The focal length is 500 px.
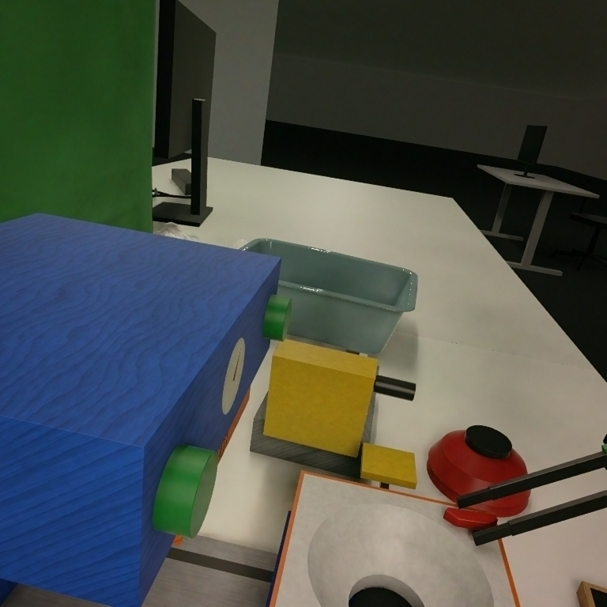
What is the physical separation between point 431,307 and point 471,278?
0.988 feet

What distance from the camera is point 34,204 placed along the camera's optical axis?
44.8 cm

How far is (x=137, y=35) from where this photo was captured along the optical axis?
56.7cm

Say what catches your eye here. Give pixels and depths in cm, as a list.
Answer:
- small red block (461, 515): 32.8 cm
- grey box station (294, 414): 46.9 cm

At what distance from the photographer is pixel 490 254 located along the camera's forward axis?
1540 millimetres

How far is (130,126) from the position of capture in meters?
0.59

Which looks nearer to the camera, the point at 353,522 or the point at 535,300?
the point at 353,522

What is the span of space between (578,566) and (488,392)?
295 mm

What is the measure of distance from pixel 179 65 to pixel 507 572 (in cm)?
115.9

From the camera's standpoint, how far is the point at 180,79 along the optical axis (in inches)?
45.71

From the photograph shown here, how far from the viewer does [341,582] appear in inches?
12.19

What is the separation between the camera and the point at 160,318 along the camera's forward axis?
23.0 cm

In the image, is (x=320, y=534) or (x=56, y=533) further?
(x=320, y=534)

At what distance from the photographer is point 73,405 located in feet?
0.53

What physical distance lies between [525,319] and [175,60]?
3.037 feet

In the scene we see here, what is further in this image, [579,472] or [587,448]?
[587,448]

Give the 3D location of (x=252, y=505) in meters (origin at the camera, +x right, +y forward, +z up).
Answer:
(-0.046, 0.455, -0.182)

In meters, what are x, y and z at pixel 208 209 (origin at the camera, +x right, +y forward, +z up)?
(-0.284, 1.505, 0.282)
